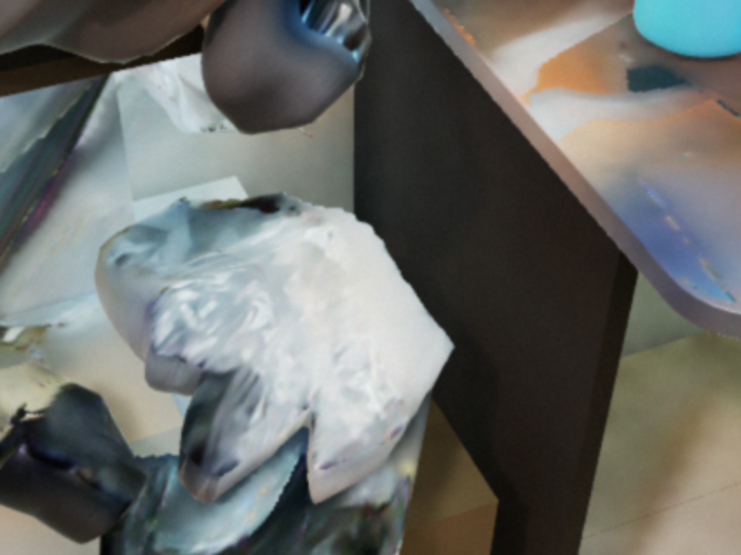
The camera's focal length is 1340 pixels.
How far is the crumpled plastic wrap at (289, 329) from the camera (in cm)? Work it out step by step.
Real size ≈ 18.6 cm
Edge pixels: (165, 392), (400, 275)
Size in pixels = sqrt((400 - 165)^2 + (392 - 275)^2) = 263 px
Depth = focal length * real size / size in pixels = 1340 * 18.6 / 263 = 94.8 cm
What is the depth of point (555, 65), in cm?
83.6
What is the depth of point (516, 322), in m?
1.020
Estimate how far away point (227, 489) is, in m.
0.921
